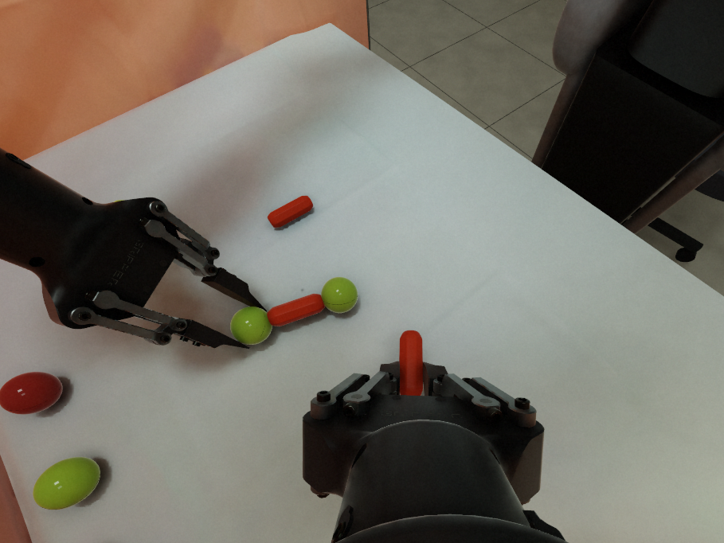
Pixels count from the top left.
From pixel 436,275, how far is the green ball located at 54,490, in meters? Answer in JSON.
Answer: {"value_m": 0.344}
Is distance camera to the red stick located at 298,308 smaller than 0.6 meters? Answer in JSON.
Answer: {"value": true}
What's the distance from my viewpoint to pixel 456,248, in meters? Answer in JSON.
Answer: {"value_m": 0.320}
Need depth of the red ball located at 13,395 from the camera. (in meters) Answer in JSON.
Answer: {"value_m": 0.254}
